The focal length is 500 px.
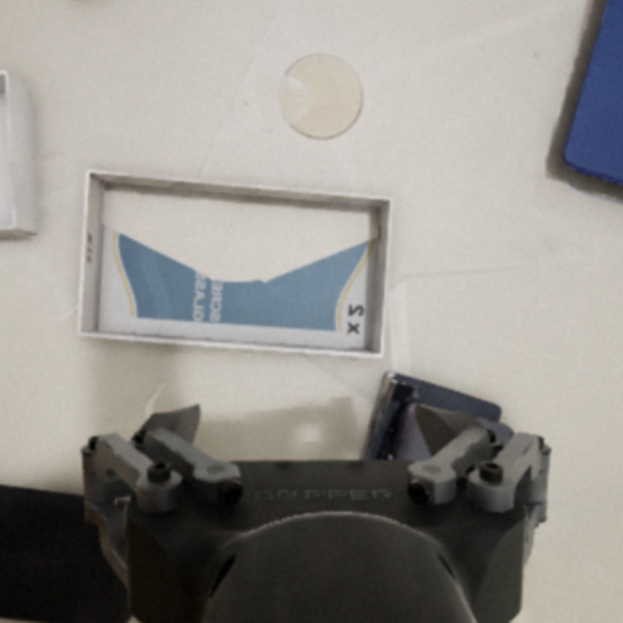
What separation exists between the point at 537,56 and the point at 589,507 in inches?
11.00

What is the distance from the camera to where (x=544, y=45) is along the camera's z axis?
1.011 ft

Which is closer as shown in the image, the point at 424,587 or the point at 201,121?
the point at 424,587

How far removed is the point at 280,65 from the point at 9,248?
19.4 cm

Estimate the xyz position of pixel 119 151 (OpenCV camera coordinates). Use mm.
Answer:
(-114, -95, 290)

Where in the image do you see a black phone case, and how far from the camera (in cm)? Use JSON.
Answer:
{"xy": [24, 543], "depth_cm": 28.0}

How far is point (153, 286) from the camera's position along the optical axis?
0.963 ft

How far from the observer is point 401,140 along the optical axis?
30.3 cm

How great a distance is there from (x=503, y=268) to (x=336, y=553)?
267 mm

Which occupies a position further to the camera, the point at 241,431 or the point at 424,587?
the point at 241,431

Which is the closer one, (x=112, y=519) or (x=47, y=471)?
(x=112, y=519)

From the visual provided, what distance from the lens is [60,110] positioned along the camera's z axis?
0.939ft

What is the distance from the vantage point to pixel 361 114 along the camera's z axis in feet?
0.99

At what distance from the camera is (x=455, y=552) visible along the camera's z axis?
0.334ft

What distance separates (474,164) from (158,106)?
0.19 metres

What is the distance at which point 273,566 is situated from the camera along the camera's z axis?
79 mm

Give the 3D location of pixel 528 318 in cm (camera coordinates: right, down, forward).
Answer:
(13.3, 0.4, 31.3)

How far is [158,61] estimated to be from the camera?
29.0 centimetres
